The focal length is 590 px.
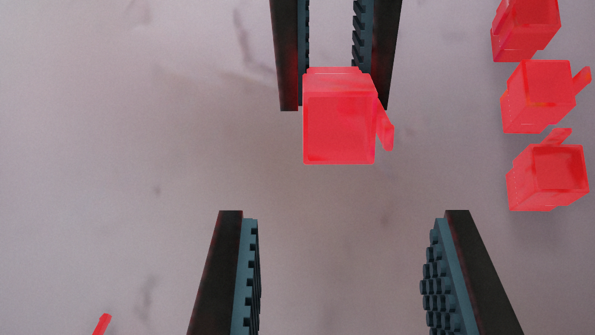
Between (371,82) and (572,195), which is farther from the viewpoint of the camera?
(572,195)

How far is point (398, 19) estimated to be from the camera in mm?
149

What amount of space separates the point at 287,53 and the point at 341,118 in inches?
0.87

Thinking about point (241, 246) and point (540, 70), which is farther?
point (540, 70)

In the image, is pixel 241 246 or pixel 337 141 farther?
pixel 337 141

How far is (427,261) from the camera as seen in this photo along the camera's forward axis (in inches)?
4.78

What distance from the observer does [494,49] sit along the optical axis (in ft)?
0.775

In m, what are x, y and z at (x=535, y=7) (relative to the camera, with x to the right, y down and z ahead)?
(0.092, -0.062, 0.228)

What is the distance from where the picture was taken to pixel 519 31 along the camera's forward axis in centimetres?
21.4

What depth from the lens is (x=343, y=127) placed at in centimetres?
15.1

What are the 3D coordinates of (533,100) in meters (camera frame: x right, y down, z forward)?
(0.087, -0.025, 0.217)

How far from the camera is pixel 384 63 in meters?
0.153

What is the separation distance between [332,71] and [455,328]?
0.250ft

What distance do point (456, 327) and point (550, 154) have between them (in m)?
0.123

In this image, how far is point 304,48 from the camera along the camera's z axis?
6.01 inches

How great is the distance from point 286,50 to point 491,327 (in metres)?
0.086

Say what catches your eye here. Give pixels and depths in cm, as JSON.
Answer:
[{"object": "red plastic connector housing", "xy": [558, 175], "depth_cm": 20.8}, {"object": "loose red housing", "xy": [332, 132], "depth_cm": 15.1}]

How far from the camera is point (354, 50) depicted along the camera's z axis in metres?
0.168
